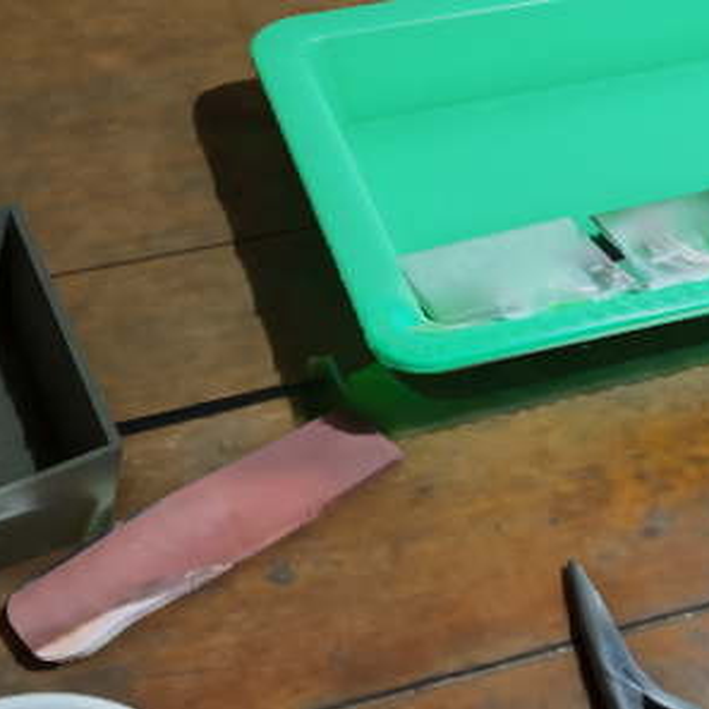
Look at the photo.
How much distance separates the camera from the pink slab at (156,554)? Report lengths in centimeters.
Close to 35.9 cm.
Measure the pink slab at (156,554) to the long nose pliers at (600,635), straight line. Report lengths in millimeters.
approx 127 mm
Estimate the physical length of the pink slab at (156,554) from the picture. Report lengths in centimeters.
Best guess, 11.8 cm.
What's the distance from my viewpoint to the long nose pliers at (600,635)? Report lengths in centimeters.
That's 34.8 cm.
